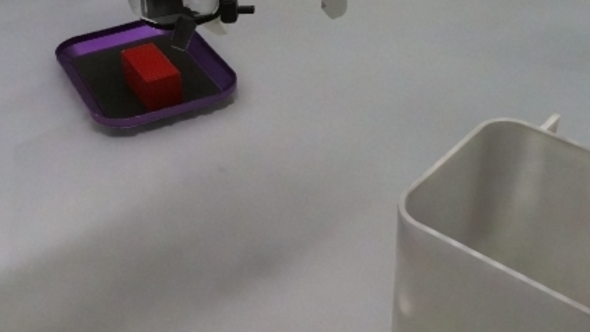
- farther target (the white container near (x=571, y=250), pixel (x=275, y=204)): Pixel (x=275, y=204).
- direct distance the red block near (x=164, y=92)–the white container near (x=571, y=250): 24.2 centimeters.
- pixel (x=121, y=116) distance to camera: 40.8 centimeters.
